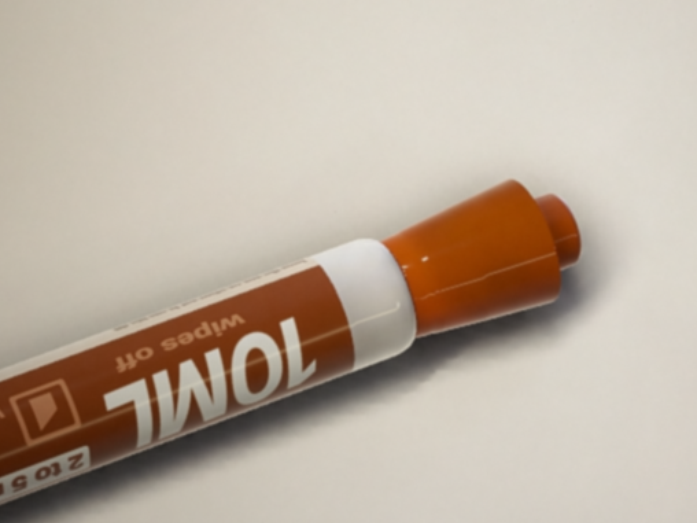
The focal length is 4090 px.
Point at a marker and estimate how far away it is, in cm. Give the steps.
Location: (195, 360)
Opposite edges: (164, 310), (207, 425)
Apparent size = √((207 - 164)² + (425 - 310)²) = 123 px
Physical size ≈ 1.7 cm
Distance = focal length × physical size / apparent size = 4090 × 1.7 / 123 = 56.5 cm
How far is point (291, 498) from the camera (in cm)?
57.6
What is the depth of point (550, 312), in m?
0.596
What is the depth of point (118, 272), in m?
0.588
